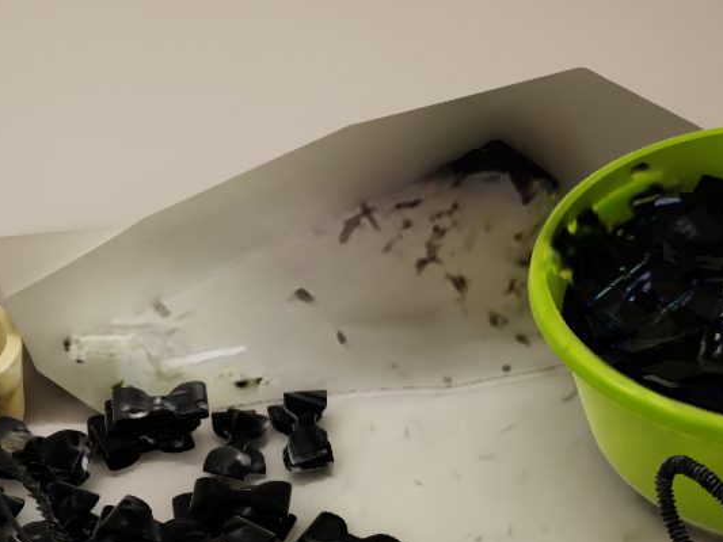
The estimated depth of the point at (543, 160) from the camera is 2.3 meters.
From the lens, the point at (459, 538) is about 2.1 meters away.
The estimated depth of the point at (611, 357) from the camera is 2.1 meters.
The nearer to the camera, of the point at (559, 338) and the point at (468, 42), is the point at (559, 338).
